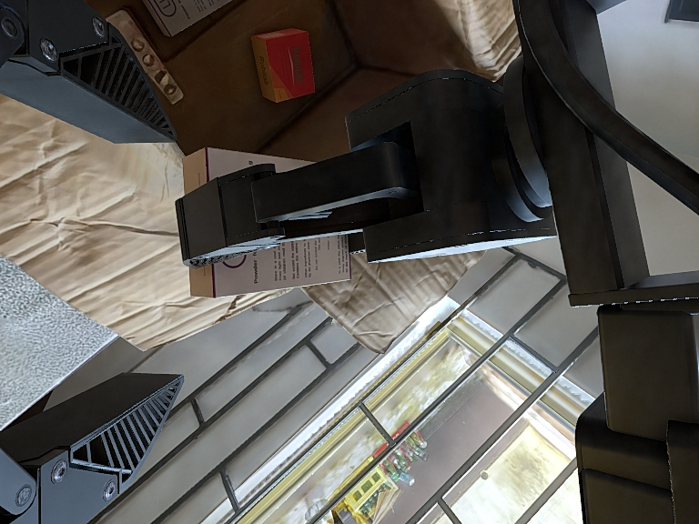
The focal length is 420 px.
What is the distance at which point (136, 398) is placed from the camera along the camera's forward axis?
0.473ft

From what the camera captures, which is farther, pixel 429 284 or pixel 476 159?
pixel 429 284

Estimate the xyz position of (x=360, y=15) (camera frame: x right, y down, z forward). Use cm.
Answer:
(1.3, -28.3, 48.0)

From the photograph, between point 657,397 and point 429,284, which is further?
point 429,284

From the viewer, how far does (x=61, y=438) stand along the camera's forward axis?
11.4 centimetres

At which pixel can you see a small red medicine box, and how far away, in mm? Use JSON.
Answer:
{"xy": [283, 68], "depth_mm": 471}

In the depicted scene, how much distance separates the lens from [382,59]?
0.511m

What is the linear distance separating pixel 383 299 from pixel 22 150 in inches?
11.71

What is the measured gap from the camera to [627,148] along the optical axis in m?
0.108

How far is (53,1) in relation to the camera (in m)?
0.105

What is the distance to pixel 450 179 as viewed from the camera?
123mm

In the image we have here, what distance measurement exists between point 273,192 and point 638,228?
11.9cm

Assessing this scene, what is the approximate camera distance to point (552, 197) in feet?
0.396

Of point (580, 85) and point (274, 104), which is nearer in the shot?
point (580, 85)

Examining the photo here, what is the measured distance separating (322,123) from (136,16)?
0.702ft

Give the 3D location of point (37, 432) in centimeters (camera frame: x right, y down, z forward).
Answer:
(-8.8, 4.8, 11.8)

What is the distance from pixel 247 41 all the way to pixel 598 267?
47.3 cm

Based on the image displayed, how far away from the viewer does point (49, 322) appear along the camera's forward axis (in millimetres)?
493
